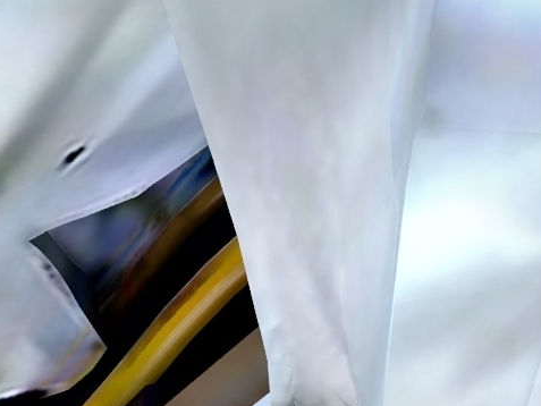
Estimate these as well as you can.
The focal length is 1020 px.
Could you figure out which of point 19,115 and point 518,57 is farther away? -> Probably point 19,115.
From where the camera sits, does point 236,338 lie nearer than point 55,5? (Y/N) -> N
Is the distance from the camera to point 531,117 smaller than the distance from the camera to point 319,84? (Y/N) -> N
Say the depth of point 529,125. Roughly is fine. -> I'd say 35 cm.
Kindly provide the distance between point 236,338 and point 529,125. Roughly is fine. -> About 125 cm apart.
